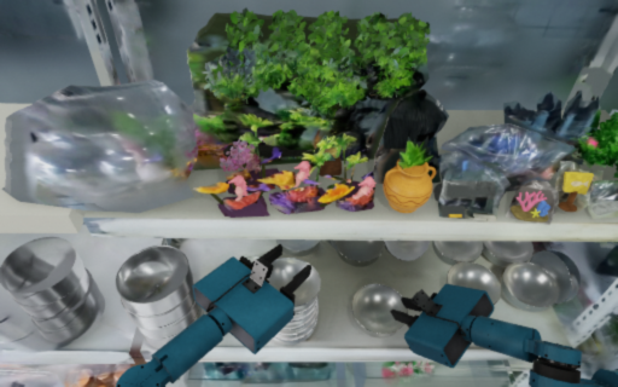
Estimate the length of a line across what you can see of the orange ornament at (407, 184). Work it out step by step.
Real size ≈ 10.4 cm
Edges: (402, 212), (416, 143)
Apparent size = √((416 − 402)² + (212 − 143)²) = 70 px
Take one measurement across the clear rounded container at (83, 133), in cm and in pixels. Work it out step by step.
Real size ≈ 18.4 cm
Edges: (100, 86), (100, 211)
Apparent size = 211 − 86 = 125 px
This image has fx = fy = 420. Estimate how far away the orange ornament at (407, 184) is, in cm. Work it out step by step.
Depth = focal length × real size ÷ apparent size = 420 × 10.4 ÷ 70 = 62.4 cm
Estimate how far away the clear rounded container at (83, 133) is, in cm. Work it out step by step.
Depth = focal length × real size ÷ apparent size = 420 × 18.4 ÷ 125 = 61.8 cm
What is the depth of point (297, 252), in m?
0.97
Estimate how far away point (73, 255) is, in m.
0.84
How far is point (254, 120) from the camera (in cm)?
61.9
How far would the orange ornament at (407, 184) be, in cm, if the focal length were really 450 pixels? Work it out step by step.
Depth = focal length × real size ÷ apparent size = 450 × 10.4 ÷ 70 = 66.9 cm
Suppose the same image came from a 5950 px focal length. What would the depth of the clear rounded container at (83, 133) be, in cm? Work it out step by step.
Depth = focal length × real size ÷ apparent size = 5950 × 18.4 ÷ 125 = 875.8 cm
